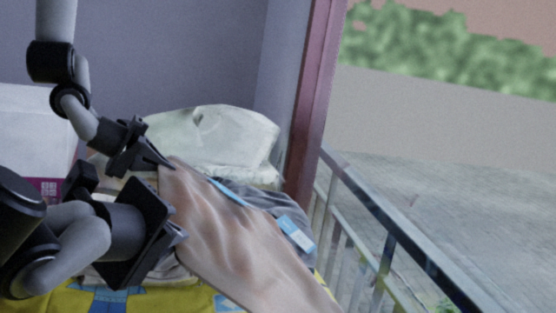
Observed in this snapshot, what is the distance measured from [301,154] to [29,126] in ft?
2.532

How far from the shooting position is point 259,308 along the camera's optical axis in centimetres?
51.5

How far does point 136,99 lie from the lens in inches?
79.45

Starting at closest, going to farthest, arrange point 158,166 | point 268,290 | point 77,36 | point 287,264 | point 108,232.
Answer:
1. point 108,232
2. point 268,290
3. point 287,264
4. point 158,166
5. point 77,36

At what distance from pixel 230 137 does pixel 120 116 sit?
2.903 feet

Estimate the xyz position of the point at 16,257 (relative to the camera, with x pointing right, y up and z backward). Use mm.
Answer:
(-199, -77, -352)

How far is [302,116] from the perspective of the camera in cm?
143.0

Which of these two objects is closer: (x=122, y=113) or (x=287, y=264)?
(x=287, y=264)

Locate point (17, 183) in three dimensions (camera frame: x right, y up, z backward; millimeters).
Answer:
(-194, -20, -343)

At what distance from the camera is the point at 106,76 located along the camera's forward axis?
6.439 feet

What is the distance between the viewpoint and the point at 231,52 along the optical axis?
2.043 metres

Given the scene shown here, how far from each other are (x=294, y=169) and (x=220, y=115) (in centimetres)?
33.6

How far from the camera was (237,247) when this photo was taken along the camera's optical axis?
25.28 inches

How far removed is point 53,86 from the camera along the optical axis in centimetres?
193.1

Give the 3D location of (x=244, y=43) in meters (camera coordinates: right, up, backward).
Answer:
(-0.148, 0.503, -2.042)

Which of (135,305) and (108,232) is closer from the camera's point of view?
(108,232)

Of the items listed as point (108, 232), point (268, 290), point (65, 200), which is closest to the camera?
point (108, 232)

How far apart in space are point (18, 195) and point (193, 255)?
0.229m

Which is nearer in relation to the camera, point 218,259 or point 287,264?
point 218,259

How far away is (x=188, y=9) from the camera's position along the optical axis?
195.2cm

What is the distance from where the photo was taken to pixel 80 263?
1.271ft

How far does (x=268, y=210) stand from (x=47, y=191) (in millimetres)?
640

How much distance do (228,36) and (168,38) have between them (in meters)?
0.253
